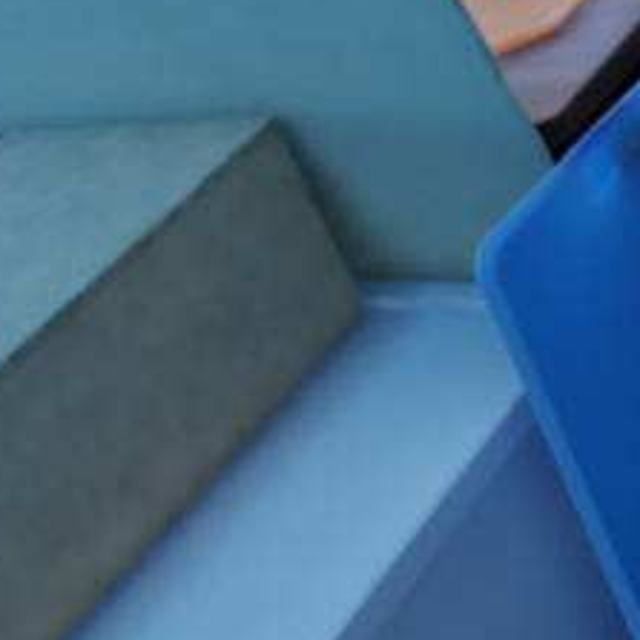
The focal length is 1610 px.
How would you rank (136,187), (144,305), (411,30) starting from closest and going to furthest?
(411,30), (144,305), (136,187)

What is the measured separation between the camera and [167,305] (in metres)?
0.847

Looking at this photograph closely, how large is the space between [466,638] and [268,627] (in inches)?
4.54

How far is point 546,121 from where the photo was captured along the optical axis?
2.646 feet

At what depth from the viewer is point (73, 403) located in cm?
80.6

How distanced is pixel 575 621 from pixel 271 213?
280 millimetres

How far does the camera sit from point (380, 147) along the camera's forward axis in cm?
87.1

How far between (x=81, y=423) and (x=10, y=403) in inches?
1.73

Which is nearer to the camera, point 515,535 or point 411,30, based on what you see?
point 411,30

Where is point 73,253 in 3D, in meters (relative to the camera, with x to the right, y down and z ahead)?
(-0.127, -0.035, 0.848)

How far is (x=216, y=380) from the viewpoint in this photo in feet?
2.866

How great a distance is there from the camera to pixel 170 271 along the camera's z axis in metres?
0.847

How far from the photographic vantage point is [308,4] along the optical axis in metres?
0.812

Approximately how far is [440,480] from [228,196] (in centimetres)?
20.0

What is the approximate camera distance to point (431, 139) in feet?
2.760

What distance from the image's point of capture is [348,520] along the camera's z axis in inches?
31.22

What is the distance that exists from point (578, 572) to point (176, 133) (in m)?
0.337

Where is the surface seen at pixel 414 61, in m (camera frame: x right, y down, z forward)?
(0.047, -0.130, 0.802)

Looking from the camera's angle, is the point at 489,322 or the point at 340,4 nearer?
the point at 340,4

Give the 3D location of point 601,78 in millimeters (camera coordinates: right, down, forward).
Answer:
(147, -126, 831)

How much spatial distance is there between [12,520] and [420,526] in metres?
0.193

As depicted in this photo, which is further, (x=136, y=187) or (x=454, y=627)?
(x=136, y=187)

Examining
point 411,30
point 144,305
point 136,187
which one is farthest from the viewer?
point 136,187
